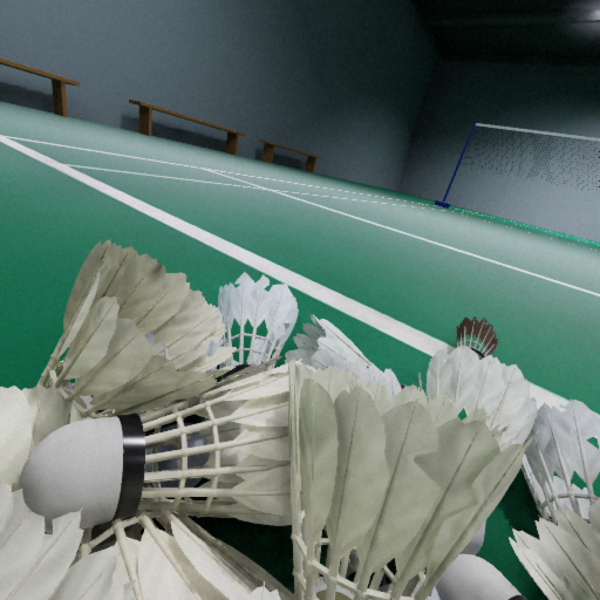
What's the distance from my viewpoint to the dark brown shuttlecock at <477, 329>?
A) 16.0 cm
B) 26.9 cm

B)

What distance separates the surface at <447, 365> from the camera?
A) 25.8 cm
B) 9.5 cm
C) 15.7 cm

C)

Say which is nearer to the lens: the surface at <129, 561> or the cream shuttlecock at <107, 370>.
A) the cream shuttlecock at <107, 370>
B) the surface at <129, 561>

B)

